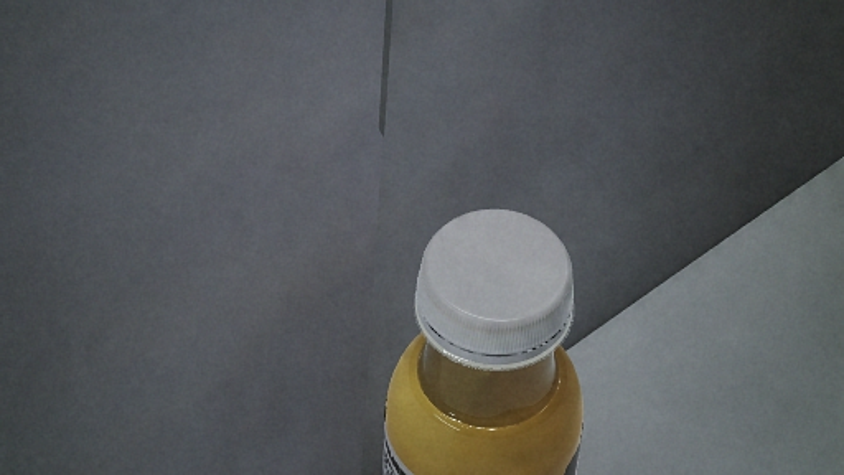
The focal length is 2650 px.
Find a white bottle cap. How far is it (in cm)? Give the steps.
Position in the image: (490, 263)
Edge pixels: (417, 286), (573, 286)
Size in the image = 573 - 417 = 156 px
True size: about 3.9 cm
Depth = focal length * true size / size in the image = 2650 * 3.9 / 156 = 66.2 cm
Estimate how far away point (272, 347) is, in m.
0.733
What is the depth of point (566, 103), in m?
0.767
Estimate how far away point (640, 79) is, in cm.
79.1
